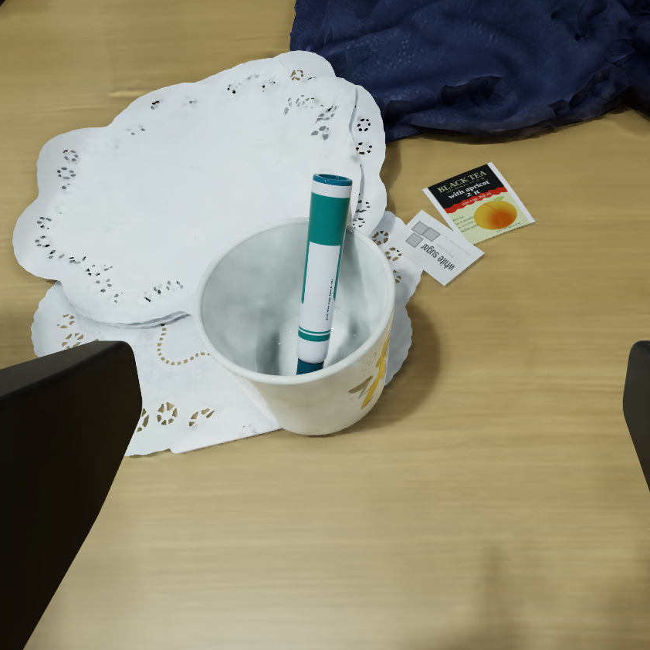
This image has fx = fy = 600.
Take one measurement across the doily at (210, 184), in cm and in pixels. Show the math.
Physical span ≈ 23.8 cm
Endpoints: (27, 271), (350, 119)
Span in pixels = √((350 - 27)² + (271 - 119)²) = 357 px
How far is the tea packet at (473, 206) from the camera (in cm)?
45.4
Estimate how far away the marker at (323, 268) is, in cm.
30.6
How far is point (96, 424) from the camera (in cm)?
6.7
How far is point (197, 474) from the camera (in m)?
0.326
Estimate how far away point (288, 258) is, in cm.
32.6
